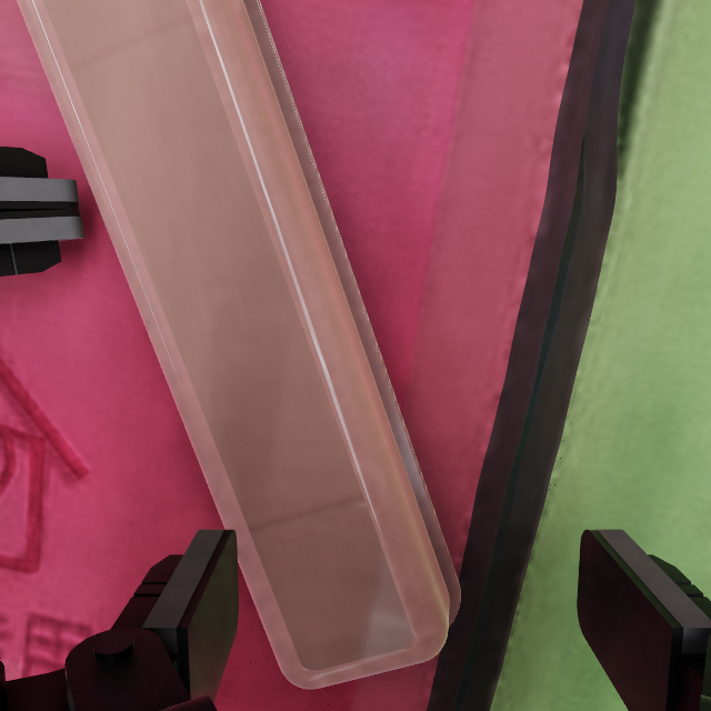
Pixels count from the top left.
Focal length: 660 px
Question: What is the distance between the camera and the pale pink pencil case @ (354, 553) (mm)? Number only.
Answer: 148

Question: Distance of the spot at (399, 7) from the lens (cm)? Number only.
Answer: 15.2

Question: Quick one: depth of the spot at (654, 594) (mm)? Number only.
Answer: 103

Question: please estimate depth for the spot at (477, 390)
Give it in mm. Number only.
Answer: 166

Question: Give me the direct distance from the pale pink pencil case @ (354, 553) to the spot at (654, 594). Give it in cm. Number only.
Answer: 6.5

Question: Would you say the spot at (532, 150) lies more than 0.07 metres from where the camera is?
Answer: Yes

